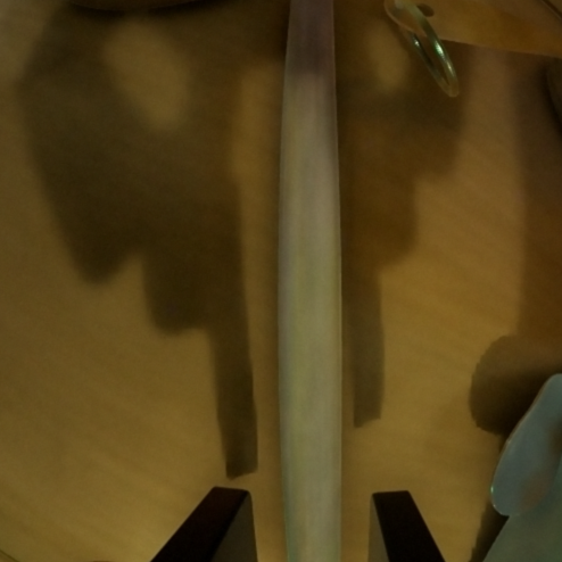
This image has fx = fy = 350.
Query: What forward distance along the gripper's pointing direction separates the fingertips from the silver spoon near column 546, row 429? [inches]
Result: 1.4 inches
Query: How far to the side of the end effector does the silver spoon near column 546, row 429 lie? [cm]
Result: Right by 7.4 centimetres
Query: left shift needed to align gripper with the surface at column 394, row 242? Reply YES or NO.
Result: NO
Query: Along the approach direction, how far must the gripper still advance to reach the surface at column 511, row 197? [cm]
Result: 3.1 centimetres
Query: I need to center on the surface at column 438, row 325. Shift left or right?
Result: Right
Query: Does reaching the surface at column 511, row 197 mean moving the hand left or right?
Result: Right
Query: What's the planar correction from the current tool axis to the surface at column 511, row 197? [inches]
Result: Right by 2.4 inches, then up by 3.1 inches
